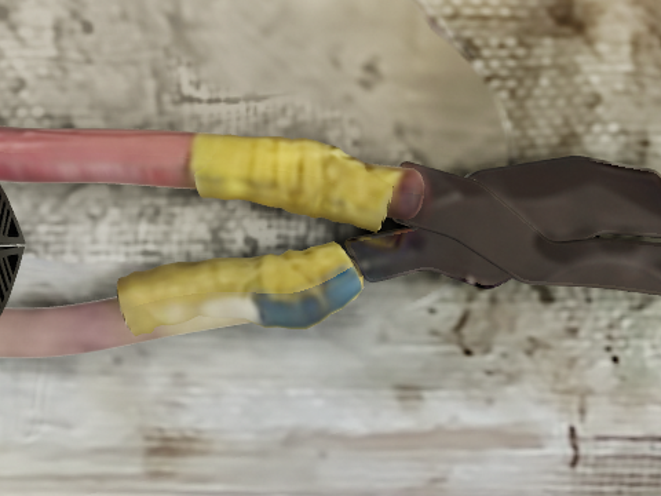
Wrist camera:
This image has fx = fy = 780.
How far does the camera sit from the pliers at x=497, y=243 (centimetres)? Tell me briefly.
Roughly 19.9 cm from the viewpoint.
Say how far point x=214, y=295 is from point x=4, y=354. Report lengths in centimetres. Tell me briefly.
I'd say 5.8 cm.
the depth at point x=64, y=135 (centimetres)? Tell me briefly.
Close to 19.3 cm.
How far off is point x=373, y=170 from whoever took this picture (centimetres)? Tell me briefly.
Maybe 19.5 cm.
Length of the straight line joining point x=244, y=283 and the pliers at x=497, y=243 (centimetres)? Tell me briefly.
About 6.5 cm apart.
